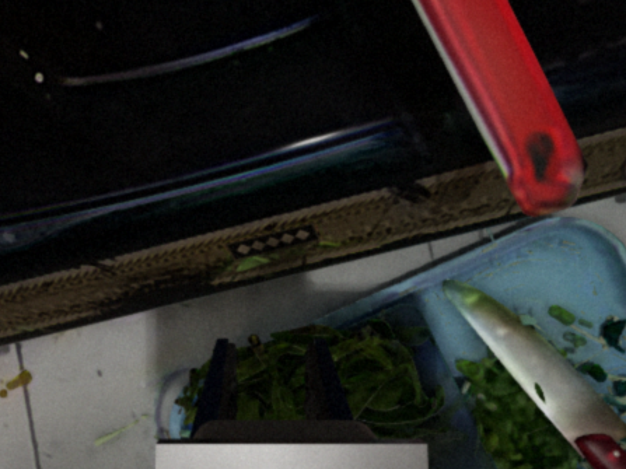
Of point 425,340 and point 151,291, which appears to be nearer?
point 151,291

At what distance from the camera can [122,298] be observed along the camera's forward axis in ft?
0.913

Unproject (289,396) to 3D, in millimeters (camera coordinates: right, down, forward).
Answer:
(-14, 91, 277)

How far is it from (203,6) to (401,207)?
5.31 inches

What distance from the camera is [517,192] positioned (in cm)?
16.4

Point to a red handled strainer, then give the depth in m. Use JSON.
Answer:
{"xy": [549, 163], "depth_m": 0.160}

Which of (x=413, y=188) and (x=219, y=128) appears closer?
(x=219, y=128)

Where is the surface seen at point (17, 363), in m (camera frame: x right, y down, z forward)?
(-0.215, 0.094, 0.343)

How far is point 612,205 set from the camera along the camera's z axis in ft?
1.109

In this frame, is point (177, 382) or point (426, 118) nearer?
point (426, 118)

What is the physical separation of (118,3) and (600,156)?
24.0 centimetres

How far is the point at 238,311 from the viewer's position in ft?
1.118

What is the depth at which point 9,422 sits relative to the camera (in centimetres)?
34.1

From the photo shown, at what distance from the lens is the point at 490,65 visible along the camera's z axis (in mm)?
156

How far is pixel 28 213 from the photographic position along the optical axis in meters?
0.226

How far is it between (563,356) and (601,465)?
62mm

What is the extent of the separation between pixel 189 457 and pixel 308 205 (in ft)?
0.650

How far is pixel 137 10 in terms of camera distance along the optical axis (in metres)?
0.230
